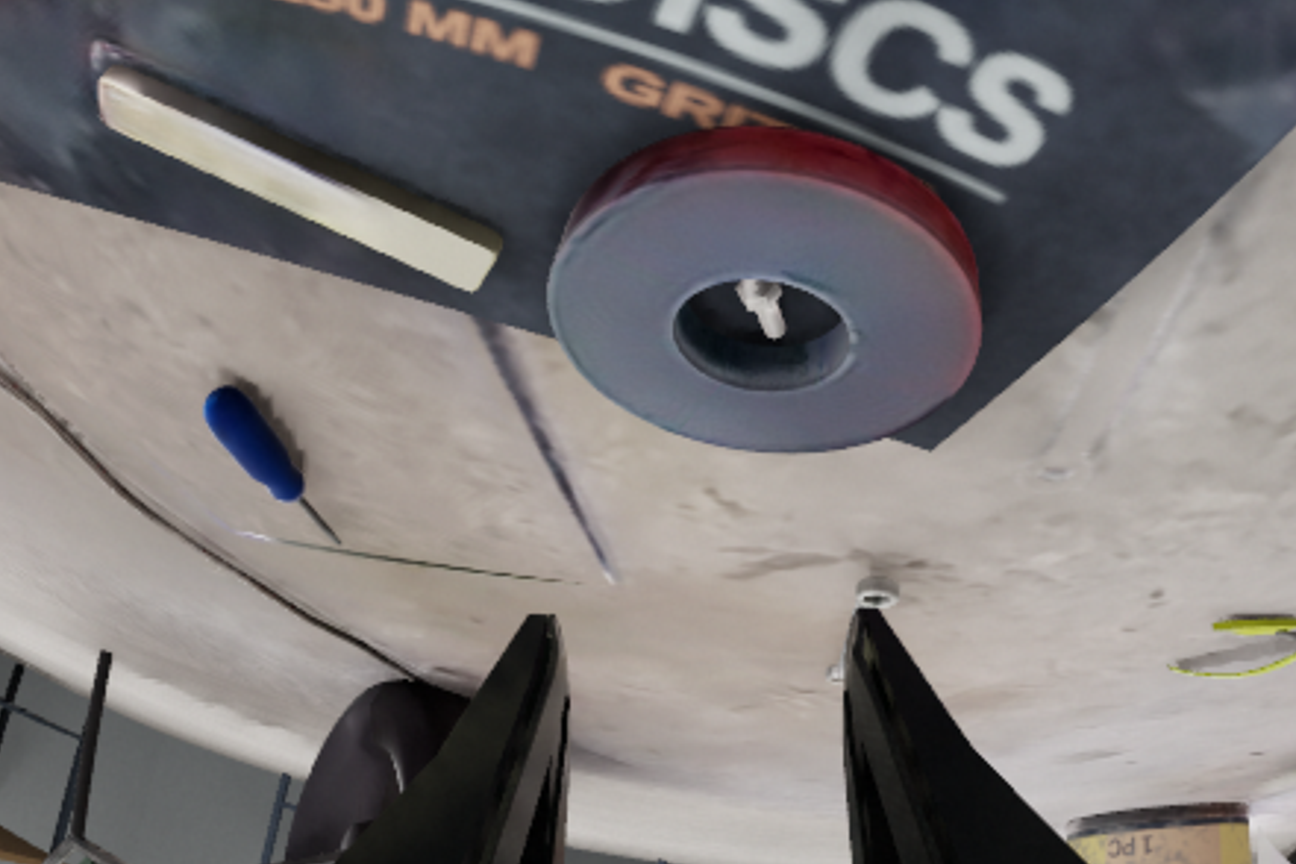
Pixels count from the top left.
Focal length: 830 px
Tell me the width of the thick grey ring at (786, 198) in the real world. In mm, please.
about 90 millimetres
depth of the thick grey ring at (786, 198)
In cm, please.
about 14.7 centimetres
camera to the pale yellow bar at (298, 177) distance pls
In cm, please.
about 16.6 centimetres
